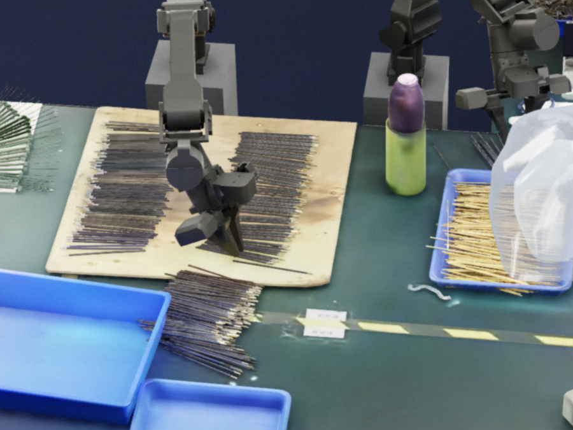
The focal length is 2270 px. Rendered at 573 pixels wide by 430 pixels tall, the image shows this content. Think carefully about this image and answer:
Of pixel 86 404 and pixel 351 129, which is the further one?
pixel 351 129

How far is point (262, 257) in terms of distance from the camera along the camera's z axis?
361.3cm

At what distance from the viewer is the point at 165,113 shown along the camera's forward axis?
350.9 cm

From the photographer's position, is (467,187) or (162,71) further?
(162,71)

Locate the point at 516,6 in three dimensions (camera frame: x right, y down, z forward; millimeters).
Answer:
(377, -342, 3712)

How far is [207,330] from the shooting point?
3481 mm

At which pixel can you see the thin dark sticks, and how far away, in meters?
(163, 206), 3.727 meters

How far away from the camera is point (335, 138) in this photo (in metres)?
3.871

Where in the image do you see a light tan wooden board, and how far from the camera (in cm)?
(307, 255), 361.9 cm

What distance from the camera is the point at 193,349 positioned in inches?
136.03

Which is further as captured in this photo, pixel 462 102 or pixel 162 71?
pixel 162 71

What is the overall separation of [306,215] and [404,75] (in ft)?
0.922

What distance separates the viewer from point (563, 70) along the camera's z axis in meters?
3.963

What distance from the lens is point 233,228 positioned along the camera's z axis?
141.43 inches

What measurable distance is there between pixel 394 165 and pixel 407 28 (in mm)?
305

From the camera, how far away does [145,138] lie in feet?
12.714

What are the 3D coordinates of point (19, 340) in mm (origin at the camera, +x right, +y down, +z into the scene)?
(-411, 193, 3489)

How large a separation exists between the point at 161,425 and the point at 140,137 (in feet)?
2.314

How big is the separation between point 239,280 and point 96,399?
12.82 inches
